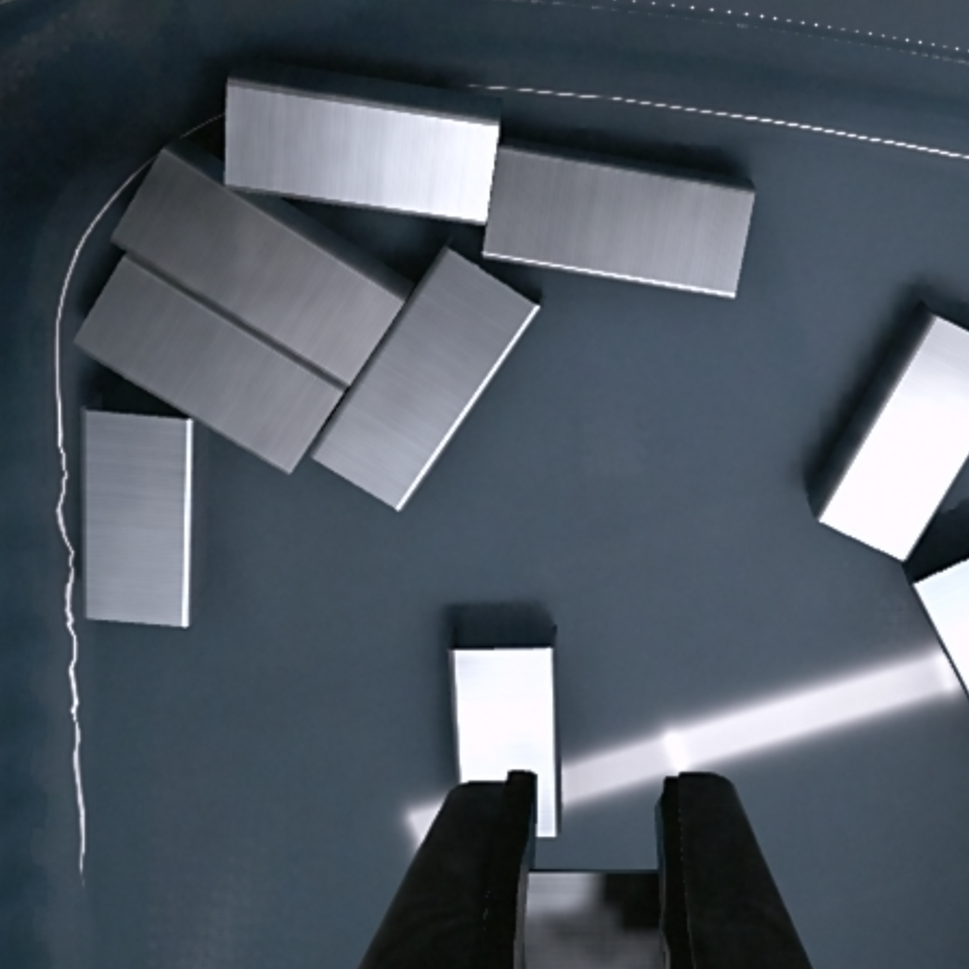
Input: Tell me if the tool tip is pointed at the silver staples at 256,256 with no more than 1 in of miss. Write 1 for yes and 0 for no.
Output: 0
Input: Robot, how far forward along the gripper's axis is the grey staples at 311,159 from your fingertips, in inches?
Output: 3
Input: With a tolerance of 2 in, is the gripper pointed at the staples at 889,447? Write 1 for yes and 0 for no.
Output: 1
Input: With 4 in more along my pointing direction, would I still be short of the silver staples at 256,256? Write 1 for yes and 0 for no.
Output: 0
Input: The grey staples at 311,159 sit on which side of the fingers, left or right?
Output: left
